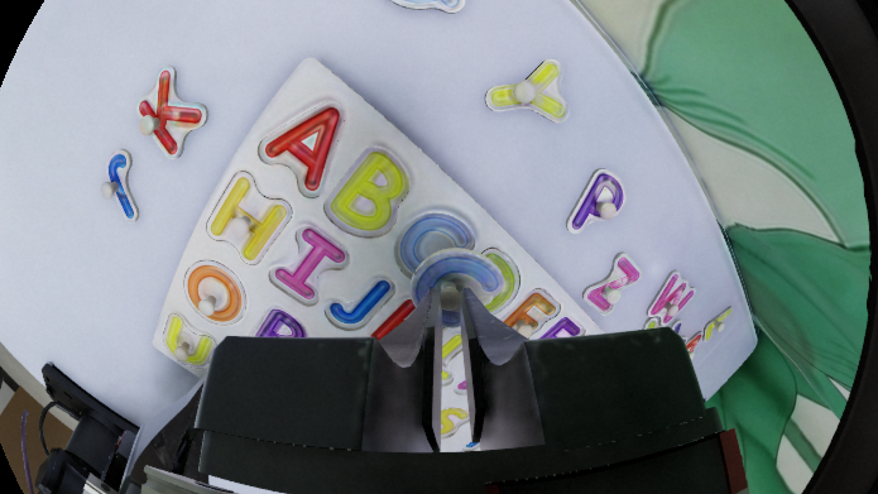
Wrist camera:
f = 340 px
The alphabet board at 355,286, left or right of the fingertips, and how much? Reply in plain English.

My estimate is 2.1 inches to the left.

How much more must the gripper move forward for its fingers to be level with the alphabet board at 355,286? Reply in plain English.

About 1.0 inches, forward only.

